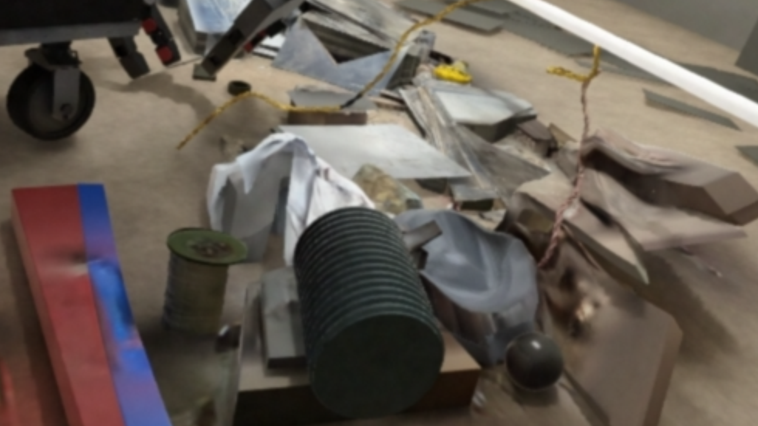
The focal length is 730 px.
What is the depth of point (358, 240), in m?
0.860
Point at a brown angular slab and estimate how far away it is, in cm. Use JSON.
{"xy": [593, 309], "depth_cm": 103.0}
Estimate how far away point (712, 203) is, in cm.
112.0
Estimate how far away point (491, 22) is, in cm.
304.0
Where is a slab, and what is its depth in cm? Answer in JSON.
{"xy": [605, 195], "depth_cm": 115.0}
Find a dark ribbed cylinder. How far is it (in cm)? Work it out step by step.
Location: (350, 279)
Endpoints: (335, 209), (357, 419)
Size in pixels = √((357 - 335)² + (419 - 209)²) = 211 px
Physical size ≈ 24.9 cm
Distance = focal length × physical size / size in pixels = 730 × 24.9 / 211 = 86.1 cm
